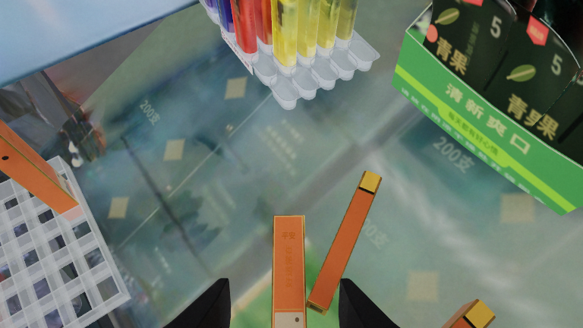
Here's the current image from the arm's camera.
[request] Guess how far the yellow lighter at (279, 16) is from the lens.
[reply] 23.9 centimeters.
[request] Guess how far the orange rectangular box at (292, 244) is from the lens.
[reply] 20.4 centimeters.
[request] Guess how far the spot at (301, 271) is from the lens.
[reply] 19.7 centimeters.
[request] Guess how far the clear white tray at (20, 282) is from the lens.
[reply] 19.5 centimeters.
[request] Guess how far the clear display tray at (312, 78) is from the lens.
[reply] 26.7 centimeters.
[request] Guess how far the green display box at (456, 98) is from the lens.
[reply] 23.2 centimeters.
